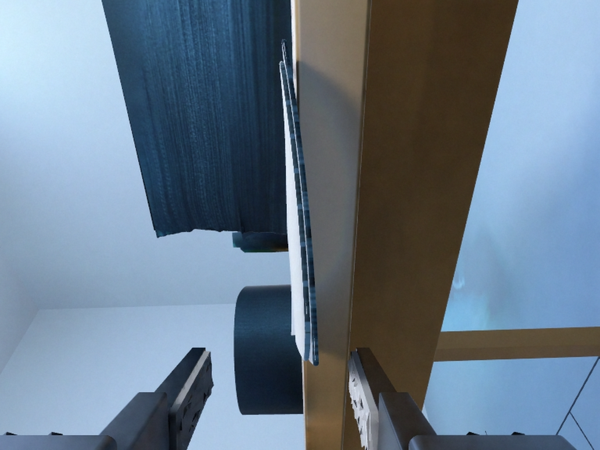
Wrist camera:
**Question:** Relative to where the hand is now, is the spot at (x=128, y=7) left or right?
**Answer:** Left.

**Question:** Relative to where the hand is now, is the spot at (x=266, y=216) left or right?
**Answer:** Left.

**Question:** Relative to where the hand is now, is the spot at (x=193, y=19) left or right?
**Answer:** Left.

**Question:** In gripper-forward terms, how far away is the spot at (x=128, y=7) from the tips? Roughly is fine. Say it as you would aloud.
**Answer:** Twenty-nine centimetres.

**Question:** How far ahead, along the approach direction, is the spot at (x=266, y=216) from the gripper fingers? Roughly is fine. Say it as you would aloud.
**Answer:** Forty centimetres.

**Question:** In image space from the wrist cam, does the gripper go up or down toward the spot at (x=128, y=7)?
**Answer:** Up.

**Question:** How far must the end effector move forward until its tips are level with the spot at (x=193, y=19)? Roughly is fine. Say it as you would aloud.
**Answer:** Thirty centimetres.

